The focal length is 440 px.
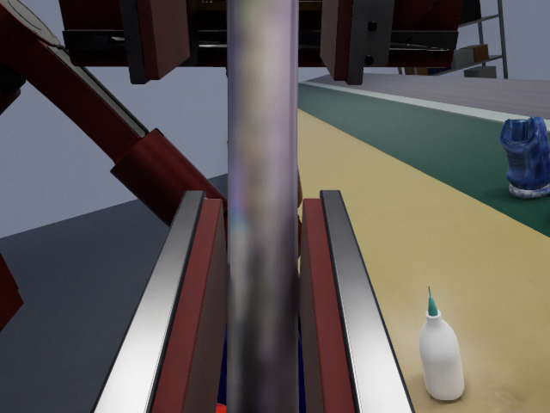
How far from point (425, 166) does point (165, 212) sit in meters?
0.815

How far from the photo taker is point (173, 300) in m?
0.054

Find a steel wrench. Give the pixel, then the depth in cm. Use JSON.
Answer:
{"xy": [268, 110], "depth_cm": 8.3}

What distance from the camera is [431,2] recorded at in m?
0.174

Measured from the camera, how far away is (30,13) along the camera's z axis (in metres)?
0.484

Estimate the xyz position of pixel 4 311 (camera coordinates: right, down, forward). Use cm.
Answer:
(-16.9, 6.6, 27.6)

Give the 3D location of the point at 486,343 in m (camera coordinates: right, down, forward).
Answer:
(0.238, 0.154, 0.496)

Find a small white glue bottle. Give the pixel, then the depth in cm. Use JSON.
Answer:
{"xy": [449, 377], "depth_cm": 42.5}

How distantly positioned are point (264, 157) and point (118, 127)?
1.439ft

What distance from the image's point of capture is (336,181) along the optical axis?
1177mm

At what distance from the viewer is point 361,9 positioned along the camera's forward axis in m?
0.097

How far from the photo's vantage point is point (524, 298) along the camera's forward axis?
550 millimetres

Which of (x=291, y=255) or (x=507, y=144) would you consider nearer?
(x=291, y=255)

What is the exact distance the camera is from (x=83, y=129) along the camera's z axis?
0.479 metres

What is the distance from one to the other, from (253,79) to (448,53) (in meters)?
0.130

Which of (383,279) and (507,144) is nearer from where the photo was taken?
(383,279)

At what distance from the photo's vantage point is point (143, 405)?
4.3cm

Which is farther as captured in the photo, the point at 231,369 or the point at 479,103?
the point at 479,103

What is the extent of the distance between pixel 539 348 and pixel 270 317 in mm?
497
